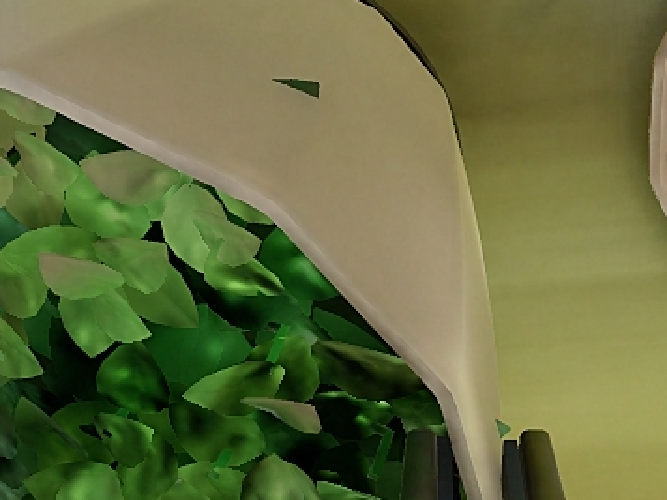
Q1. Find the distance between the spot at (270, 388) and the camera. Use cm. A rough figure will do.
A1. Somewhere near 14cm.

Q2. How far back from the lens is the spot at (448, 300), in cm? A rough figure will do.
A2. Estimated at 13cm.

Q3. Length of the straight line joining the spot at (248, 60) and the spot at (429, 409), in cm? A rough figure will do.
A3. 6cm

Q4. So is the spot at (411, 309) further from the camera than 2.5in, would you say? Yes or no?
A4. yes

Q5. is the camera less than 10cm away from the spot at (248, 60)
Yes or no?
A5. no

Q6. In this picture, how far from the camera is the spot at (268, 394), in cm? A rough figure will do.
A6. It's 14cm away.

